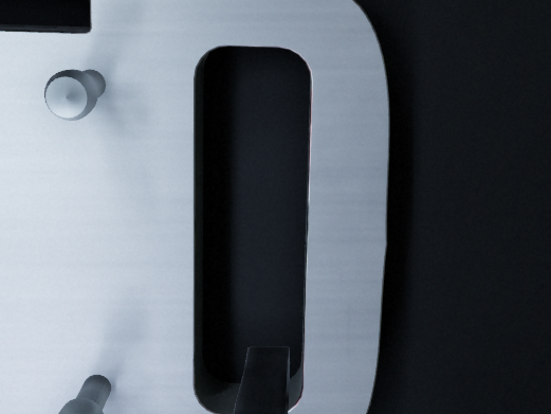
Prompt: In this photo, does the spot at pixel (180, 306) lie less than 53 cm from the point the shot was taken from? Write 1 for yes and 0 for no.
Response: 1

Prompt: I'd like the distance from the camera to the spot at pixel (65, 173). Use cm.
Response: 25 cm

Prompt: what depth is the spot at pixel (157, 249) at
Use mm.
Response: 250 mm

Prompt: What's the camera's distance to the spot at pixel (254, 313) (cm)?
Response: 28 cm

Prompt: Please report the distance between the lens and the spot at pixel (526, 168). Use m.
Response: 0.26 m

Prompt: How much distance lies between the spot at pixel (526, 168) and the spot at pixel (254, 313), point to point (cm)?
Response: 9 cm

